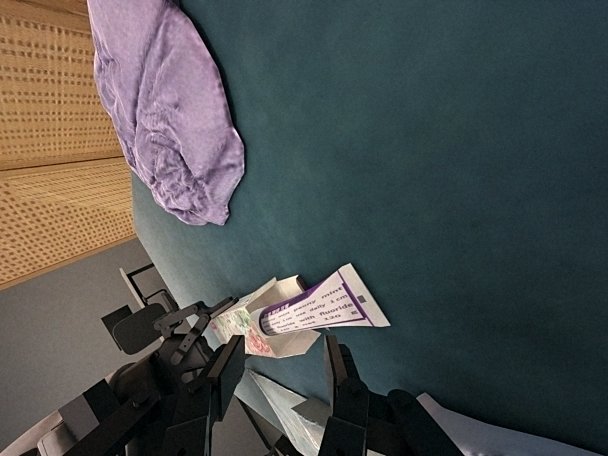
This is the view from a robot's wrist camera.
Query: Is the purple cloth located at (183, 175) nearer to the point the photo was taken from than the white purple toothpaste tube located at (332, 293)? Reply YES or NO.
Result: NO
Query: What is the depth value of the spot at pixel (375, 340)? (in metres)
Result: 0.166 m.
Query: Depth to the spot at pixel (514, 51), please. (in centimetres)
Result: 6.9 cm or so.
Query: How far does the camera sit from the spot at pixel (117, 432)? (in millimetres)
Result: It's about 71 mm away.
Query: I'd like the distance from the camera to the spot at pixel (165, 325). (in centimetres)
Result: It's about 27.7 cm away.
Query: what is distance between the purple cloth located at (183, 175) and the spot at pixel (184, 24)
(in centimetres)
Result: Best guess: 10.9 cm.
